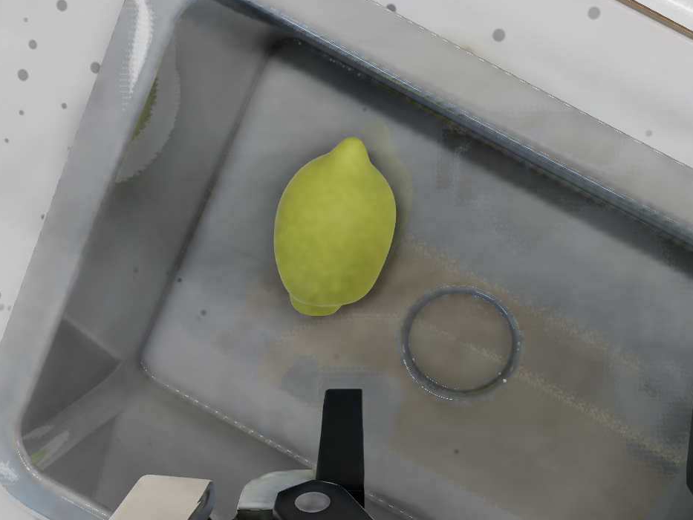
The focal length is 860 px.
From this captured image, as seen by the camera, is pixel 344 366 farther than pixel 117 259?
Yes

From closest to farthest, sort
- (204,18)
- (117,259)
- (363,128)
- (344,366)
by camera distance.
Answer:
(204,18) < (117,259) < (363,128) < (344,366)

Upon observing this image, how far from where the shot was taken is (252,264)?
308 mm

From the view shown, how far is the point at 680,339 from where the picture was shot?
284 mm

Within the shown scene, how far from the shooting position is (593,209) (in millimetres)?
279

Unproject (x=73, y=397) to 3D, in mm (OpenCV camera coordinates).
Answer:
(-92, 47, 291)

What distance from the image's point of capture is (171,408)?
0.319 metres

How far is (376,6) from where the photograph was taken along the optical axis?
0.704 ft

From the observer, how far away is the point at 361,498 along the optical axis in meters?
0.125

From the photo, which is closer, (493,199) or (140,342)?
(493,199)

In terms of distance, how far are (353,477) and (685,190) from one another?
0.127 meters

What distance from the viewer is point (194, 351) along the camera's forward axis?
1.054 feet

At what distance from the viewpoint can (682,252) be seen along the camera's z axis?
0.908 feet

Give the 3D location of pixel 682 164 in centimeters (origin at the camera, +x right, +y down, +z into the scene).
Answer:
(8.2, -2.3, 20.9)

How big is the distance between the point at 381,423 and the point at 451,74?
0.146 meters

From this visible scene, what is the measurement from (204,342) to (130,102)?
0.114m

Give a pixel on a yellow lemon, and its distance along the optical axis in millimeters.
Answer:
(333,232), 258 millimeters

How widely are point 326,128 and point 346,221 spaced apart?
4.7 centimetres
